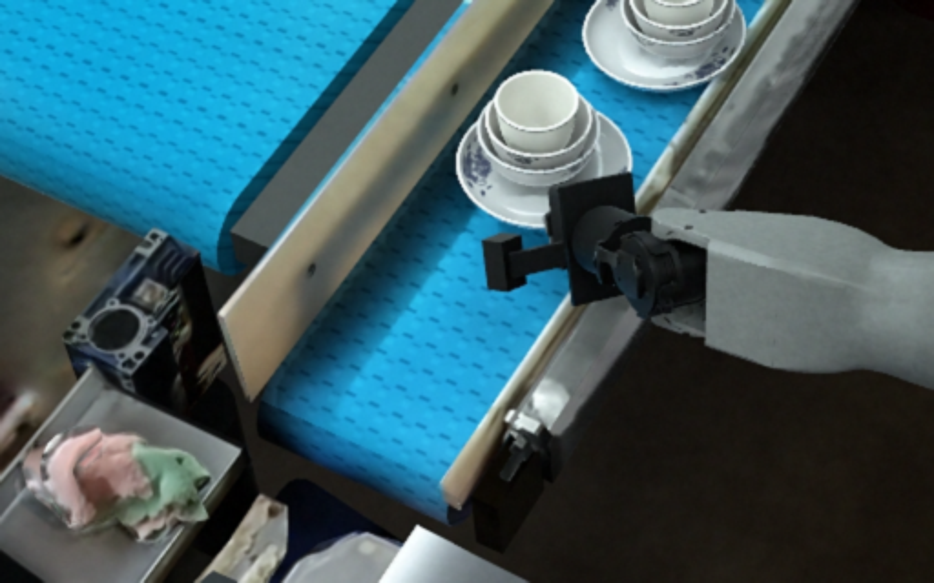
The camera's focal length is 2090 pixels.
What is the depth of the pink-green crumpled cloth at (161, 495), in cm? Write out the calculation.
True span ~ 6.6 cm
Endpoints: (135, 484), (207, 514)
Span in the image = sqrt((207 - 135)**2 + (514 - 484)**2) = 78 px
Distance = focal length * true span / span in the image = 2090 * 6.6 / 78 = 176.8 cm
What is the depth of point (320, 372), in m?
1.813
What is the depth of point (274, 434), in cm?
182.2
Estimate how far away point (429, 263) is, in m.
1.879
